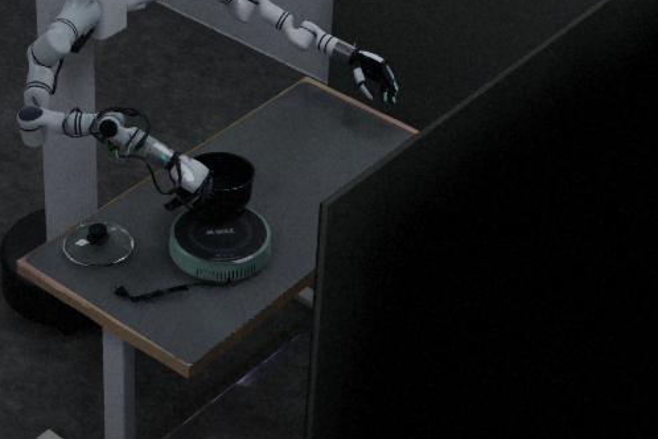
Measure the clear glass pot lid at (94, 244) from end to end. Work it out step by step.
Real size ≈ 19.1 cm
Opposite edges: (62, 244), (133, 244)
Size in pixels = 133 − 62 = 71 px
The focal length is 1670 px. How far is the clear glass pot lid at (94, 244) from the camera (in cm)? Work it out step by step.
Distance = focal length × real size ÷ size in pixels = 1670 × 19.1 ÷ 71 = 449.3 cm
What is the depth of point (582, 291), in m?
3.757
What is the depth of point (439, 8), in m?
5.866
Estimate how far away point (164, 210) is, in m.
4.637
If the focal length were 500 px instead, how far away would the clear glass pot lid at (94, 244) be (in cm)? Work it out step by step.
Distance = focal length × real size ÷ size in pixels = 500 × 19.1 ÷ 71 = 134.5 cm
